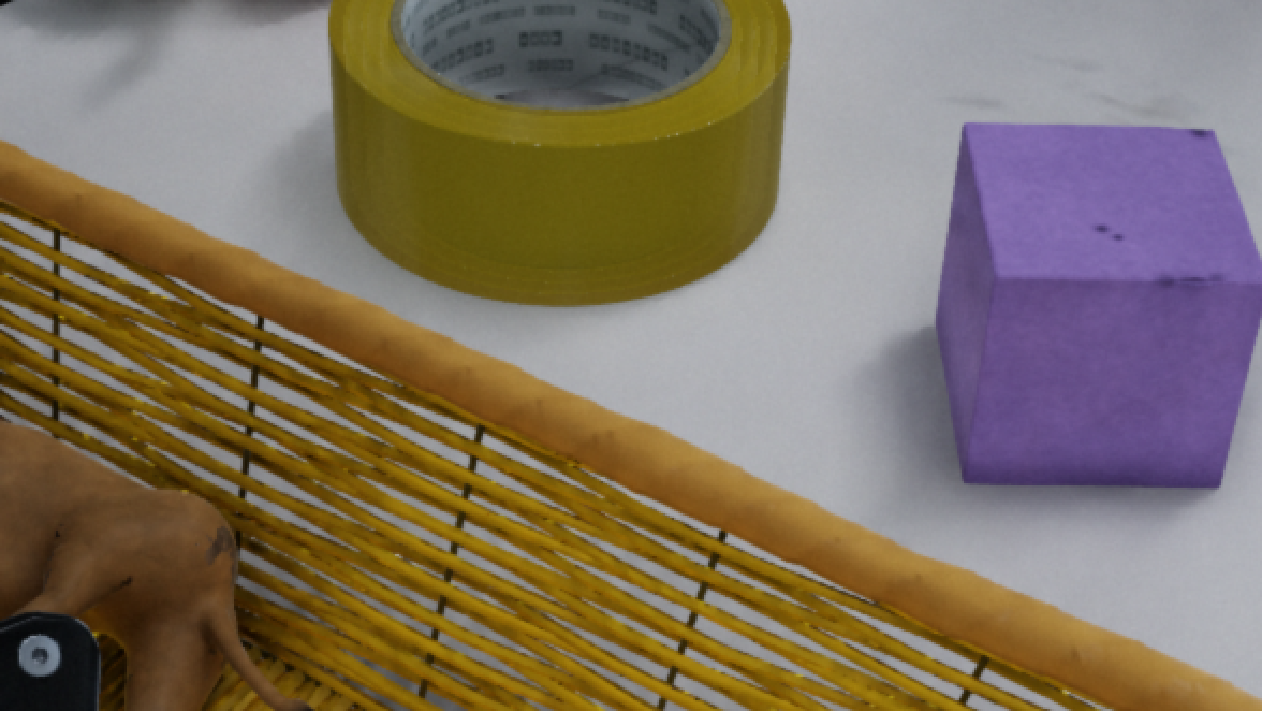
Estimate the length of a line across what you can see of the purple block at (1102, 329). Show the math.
Actual size ≈ 8.0 cm
Edges: (1099, 485), (1106, 124)
Apparent size = √((1106 − 1099)² + (485 − 124)²) = 361 px
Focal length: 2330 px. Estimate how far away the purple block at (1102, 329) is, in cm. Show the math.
Depth = focal length × actual size ÷ apparent size = 2330 × 8.0 ÷ 361 = 51.6 cm
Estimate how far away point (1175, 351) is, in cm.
49.3
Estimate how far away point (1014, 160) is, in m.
0.512
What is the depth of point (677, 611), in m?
0.475
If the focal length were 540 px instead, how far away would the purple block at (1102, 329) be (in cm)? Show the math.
Depth = focal length × actual size ÷ apparent size = 540 × 8.0 ÷ 361 = 12.0 cm
